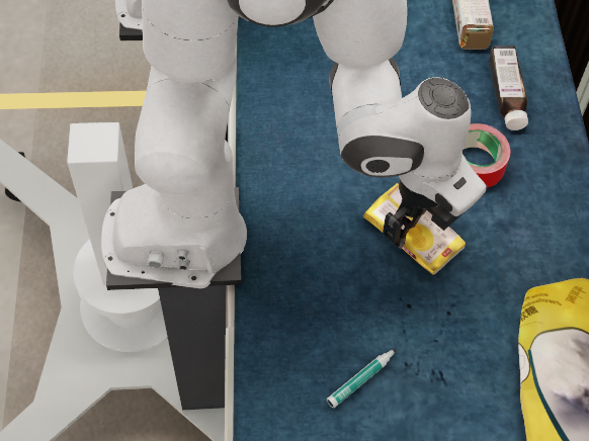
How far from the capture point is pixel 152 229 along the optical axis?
1.525 metres

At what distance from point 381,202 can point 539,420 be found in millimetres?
430

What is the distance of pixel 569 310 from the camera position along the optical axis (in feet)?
4.919

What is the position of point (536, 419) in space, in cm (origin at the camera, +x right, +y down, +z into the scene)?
(34.0, 27.9, 143.1)

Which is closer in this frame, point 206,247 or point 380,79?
point 380,79

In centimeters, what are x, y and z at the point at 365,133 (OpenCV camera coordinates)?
(9.4, -11.5, 134.8)

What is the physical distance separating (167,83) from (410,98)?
1.034 ft

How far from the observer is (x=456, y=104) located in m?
1.335

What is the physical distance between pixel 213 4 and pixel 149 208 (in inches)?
19.14

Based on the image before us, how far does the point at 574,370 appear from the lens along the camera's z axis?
144.9 centimetres

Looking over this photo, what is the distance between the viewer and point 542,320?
148.4cm

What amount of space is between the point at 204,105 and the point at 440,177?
35.6 cm

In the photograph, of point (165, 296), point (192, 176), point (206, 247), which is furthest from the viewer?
point (165, 296)

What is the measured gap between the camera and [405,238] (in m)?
1.588

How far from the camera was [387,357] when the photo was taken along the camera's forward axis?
1.516 metres

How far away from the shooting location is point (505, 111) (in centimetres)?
174.1

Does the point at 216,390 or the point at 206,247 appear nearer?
the point at 206,247
